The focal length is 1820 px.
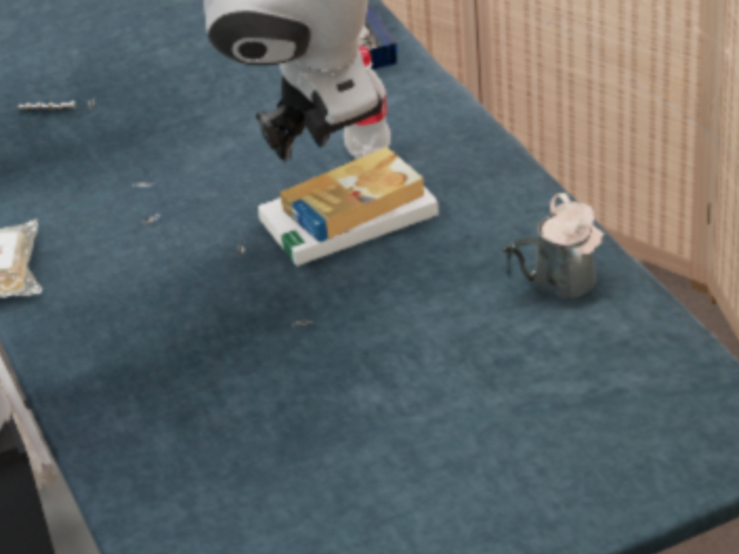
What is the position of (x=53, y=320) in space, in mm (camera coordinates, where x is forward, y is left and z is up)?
(2163, 373, -51)

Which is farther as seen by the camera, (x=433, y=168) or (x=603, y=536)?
(x=433, y=168)

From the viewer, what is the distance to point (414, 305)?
2.130 m

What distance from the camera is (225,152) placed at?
7.917ft

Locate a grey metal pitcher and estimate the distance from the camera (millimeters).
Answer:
(553, 269), 2098 millimeters

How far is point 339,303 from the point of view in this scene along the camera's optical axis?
2144 millimetres

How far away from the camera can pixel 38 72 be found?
8.563 ft

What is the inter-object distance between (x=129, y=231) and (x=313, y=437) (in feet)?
1.523

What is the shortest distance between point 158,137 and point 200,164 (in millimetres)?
94

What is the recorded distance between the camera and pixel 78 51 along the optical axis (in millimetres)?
2648

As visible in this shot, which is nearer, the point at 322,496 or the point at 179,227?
the point at 322,496

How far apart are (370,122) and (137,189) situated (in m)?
0.316

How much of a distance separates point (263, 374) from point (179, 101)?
60.1 centimetres

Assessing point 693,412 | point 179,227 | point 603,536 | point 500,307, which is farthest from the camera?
point 179,227

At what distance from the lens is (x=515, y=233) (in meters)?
2.222

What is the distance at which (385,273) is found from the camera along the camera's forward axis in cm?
218.1

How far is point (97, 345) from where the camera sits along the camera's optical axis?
2120mm

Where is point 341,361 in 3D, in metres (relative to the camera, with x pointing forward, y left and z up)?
(2.061, 0.032, -0.096)
